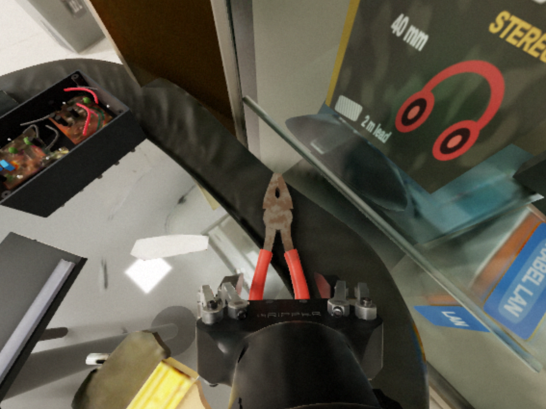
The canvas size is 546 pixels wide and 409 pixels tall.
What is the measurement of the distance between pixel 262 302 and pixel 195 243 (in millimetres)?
135

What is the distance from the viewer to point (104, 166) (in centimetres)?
27.4

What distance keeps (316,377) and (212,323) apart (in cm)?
6.6

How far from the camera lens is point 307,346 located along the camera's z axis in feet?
0.231

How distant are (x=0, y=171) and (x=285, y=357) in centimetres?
34.7

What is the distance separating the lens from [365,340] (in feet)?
0.325

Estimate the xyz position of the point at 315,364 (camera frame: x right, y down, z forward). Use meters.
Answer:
(0.012, 0.045, 0.063)

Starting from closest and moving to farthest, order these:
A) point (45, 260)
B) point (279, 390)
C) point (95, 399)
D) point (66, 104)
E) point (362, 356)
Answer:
point (279, 390), point (362, 356), point (95, 399), point (45, 260), point (66, 104)

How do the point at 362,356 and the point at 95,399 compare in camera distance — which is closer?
the point at 362,356

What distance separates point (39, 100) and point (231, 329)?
0.338 meters

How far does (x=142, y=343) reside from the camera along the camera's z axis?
0.654 ft

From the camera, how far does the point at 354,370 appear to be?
0.219ft

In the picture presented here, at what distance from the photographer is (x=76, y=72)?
28.1 cm

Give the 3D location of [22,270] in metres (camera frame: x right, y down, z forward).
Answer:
(-0.242, 0.066, 0.224)

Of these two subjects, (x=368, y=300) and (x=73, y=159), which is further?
(x=73, y=159)

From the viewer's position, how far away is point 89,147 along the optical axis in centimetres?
24.8

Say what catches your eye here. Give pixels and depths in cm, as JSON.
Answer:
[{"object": "paint brush", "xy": [141, 360], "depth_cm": 19.4}, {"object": "red-handled pliers", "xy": [281, 220], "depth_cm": 24.4}]

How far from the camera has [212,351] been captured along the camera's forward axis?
3.91 inches
